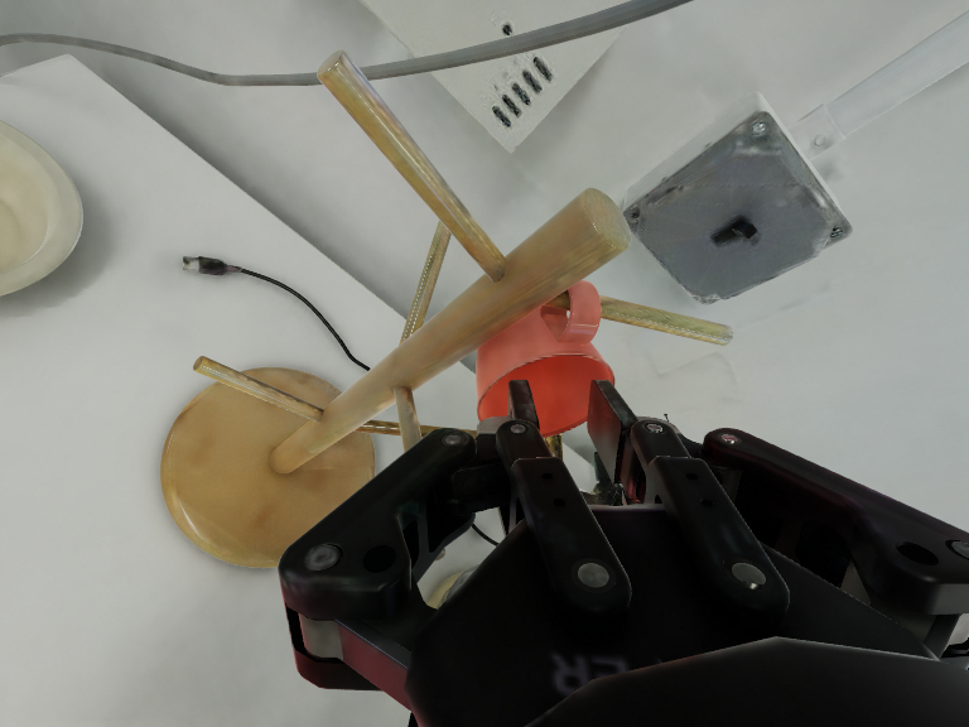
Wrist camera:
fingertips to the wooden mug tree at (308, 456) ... 22.2 cm.
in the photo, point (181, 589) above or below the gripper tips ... Below.
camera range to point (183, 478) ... 32.7 cm.
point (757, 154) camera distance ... 26.6 cm.
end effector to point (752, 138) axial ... 13.6 cm.
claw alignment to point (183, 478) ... Left by 24.1 cm, down by 11.6 cm.
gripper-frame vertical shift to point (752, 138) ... Up by 10.7 cm.
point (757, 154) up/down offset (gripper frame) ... Up by 9.8 cm.
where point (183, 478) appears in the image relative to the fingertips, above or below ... Below.
